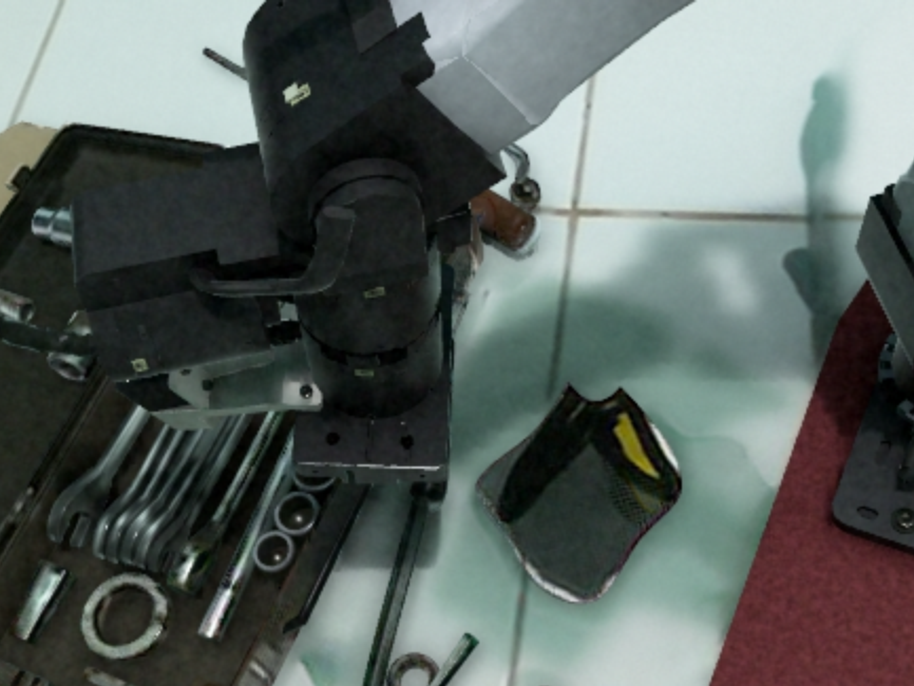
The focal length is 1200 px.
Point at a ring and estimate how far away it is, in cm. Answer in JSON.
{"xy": [161, 632], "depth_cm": 67.3}
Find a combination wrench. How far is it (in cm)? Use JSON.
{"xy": [195, 503], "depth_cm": 69.8}
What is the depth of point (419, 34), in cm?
33.2
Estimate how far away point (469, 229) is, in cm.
42.4
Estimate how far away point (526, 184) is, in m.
0.767
